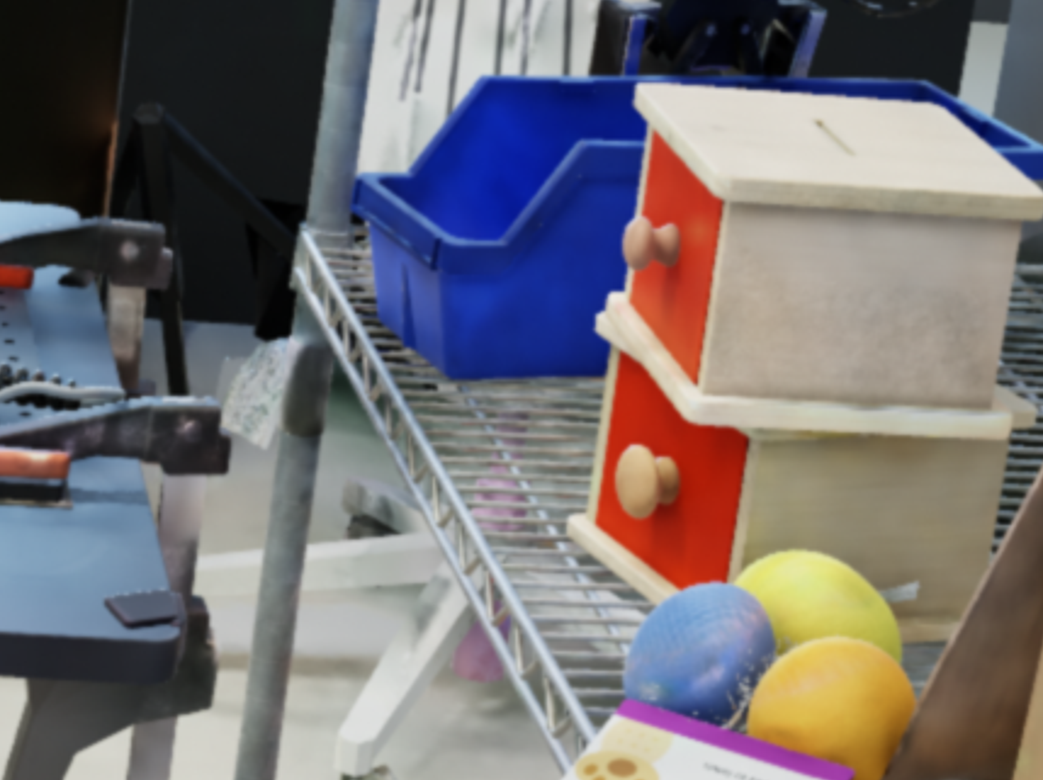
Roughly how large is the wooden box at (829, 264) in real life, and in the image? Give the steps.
Actual size ≈ 17.0 cm
Edges: (622, 249), (1013, 278)
Apparent size = √((1013 - 622)² + (278 - 249)²) = 392 px
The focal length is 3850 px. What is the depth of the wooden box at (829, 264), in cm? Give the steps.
Depth = focal length · actual size / apparent size = 3850 · 17.0 / 392 = 167.0 cm
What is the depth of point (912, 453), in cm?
170.7
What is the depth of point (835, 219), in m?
1.638
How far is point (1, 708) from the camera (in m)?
3.289
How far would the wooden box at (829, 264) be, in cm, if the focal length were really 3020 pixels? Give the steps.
Depth = focal length · actual size / apparent size = 3020 · 17.0 / 392 = 131.0 cm
